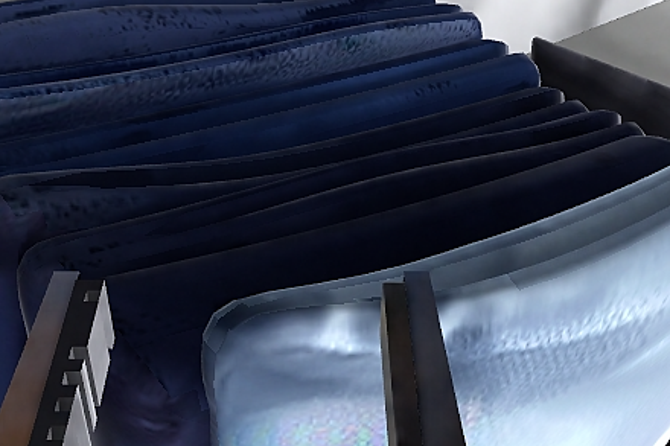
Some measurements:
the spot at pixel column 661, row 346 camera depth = 10 in.
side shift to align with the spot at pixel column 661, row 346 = 4 in right.
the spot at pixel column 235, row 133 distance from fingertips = 6 in.
